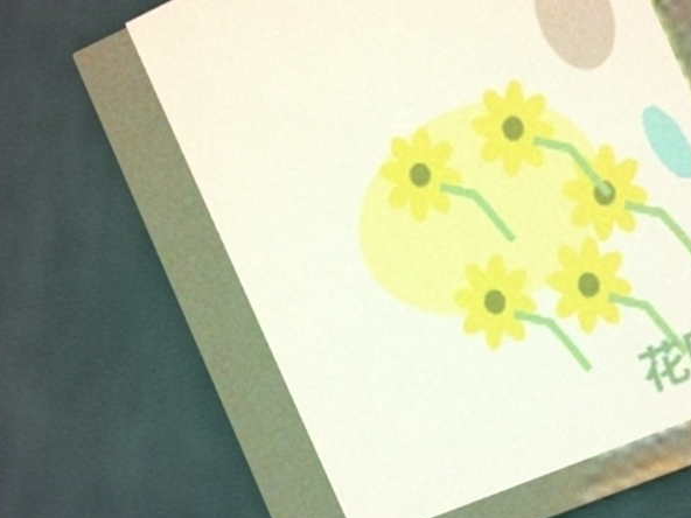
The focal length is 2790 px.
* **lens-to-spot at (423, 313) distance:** 27 in
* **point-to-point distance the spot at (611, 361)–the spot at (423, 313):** 2 in
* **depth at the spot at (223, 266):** 28 in
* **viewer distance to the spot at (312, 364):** 27 in
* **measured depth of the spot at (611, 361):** 26 in
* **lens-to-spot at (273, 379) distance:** 27 in
